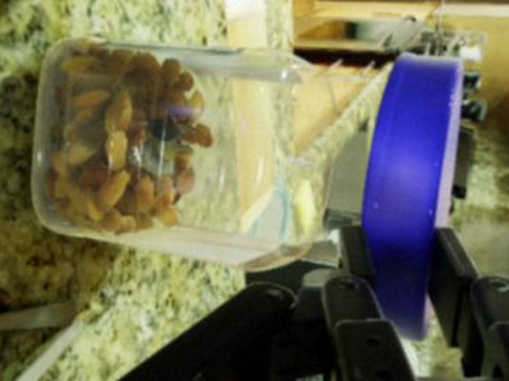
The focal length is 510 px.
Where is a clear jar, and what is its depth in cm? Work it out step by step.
Location: (113, 133)
Endpoints: (184, 258), (215, 46)
Apparent span = sqrt((215 - 184)^2 + (258 - 46)^2) = 214 px
True span ≈ 10.7 cm
Distance = focal length * true span / apparent span = 510 * 10.7 / 214 = 25.5 cm
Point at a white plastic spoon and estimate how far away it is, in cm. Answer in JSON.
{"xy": [31, 373], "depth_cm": 30.0}
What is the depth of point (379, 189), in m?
0.160
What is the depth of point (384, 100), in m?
0.168
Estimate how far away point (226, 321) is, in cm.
10.9
